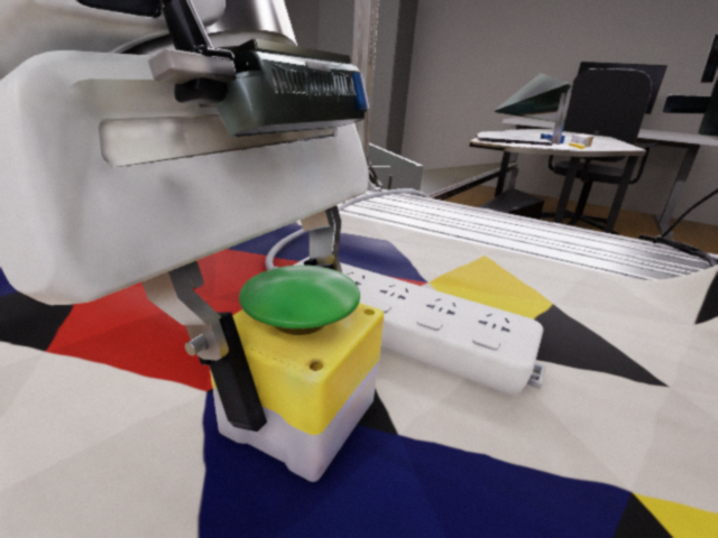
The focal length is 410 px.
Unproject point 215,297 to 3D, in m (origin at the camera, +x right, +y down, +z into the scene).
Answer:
(-0.131, 0.026, 0.374)

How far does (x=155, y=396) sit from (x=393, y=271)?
26.8 centimetres

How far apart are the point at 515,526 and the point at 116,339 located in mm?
288

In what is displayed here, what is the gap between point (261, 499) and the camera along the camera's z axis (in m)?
0.200

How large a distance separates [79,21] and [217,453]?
0.651 feet

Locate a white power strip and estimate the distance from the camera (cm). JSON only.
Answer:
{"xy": [457, 332], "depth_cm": 29.7}

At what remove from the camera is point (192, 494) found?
19.9cm

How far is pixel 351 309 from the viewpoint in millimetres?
196

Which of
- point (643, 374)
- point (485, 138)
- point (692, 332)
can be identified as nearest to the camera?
point (643, 374)

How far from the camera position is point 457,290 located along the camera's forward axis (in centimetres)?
42.2

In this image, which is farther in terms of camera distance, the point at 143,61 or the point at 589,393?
the point at 589,393

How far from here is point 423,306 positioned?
1.076 ft

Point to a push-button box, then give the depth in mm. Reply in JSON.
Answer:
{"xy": [291, 359], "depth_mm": 188}

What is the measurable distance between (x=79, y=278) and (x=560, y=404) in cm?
28.3

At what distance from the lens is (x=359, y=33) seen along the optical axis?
695 mm

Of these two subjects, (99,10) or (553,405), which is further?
(553,405)

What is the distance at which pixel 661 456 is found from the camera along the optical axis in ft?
0.794

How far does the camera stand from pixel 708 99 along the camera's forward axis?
33.0cm

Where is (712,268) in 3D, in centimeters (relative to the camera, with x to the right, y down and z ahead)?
(36.5, -0.1, 42.2)
